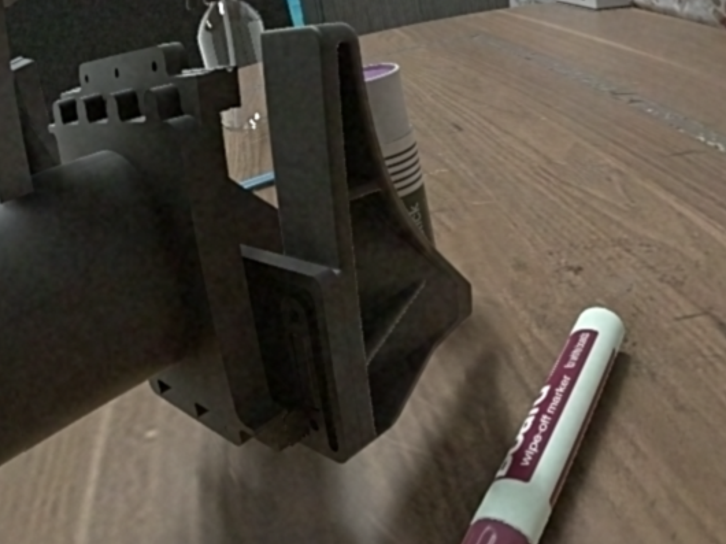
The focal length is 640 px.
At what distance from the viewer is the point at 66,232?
4.77 inches

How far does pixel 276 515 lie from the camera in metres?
0.182

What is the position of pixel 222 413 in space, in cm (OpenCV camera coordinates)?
(-3.4, 3.3, 14.8)

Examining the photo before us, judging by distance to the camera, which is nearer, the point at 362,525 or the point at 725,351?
the point at 362,525

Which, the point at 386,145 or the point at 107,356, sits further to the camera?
the point at 386,145

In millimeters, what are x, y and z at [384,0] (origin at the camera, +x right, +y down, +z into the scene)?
(39, -906, 2013)

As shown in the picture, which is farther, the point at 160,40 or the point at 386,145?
the point at 160,40

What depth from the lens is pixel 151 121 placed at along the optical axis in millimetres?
126

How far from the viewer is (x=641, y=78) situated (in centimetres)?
49.1

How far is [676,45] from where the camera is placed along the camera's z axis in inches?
23.15

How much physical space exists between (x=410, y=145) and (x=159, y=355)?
0.374 ft

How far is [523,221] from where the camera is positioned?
30.4 centimetres

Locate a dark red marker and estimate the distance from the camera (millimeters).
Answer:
(548, 444), 157 millimeters

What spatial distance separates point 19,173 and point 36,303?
0.029m

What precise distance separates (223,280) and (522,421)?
107 mm

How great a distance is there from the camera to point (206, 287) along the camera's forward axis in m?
0.131

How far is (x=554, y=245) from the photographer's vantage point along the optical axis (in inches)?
10.92

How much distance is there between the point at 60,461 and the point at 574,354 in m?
0.201
